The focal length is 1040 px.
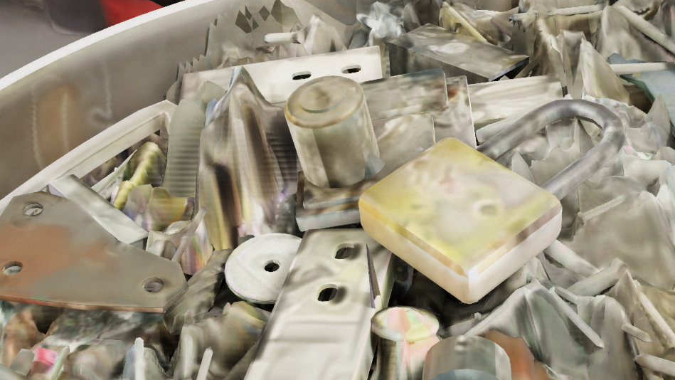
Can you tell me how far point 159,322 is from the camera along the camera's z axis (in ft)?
0.735

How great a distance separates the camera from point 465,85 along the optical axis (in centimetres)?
24.7

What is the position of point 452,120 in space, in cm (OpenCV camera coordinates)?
(2.6, -1.6, 23.8)

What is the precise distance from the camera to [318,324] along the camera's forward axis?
19.4 cm

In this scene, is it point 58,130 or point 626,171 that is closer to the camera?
point 626,171

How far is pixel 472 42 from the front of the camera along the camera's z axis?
0.935 ft

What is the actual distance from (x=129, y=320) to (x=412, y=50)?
0.359ft

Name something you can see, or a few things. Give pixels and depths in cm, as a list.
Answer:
- rusty grey metal plate [90, 267]: 21.8 cm
- small brass coloured padlock [449, 215]: 19.7 cm

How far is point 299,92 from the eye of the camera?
0.740 ft

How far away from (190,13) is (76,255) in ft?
0.337

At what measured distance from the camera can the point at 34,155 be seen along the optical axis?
27.4cm

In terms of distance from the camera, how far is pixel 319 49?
0.942 ft

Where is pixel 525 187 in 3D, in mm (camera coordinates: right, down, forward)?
(36, 0, 201)

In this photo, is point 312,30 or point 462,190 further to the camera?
point 312,30

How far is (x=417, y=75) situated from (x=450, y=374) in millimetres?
94

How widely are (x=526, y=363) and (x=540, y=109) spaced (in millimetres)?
59

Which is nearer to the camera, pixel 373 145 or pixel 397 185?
pixel 397 185

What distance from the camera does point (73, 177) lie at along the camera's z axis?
25.4cm
